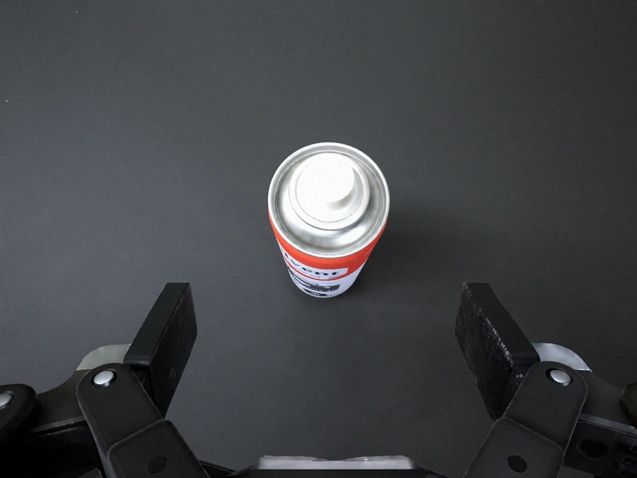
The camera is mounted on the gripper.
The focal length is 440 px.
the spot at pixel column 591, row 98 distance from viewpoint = 35.1 centimetres.
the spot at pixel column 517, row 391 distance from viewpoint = 9.2 centimetres.
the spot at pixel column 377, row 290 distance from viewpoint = 31.3 centimetres.
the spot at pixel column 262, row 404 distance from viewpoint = 29.4 centimetres.
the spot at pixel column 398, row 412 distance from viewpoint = 29.3 centimetres.
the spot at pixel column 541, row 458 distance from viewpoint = 7.3 centimetres.
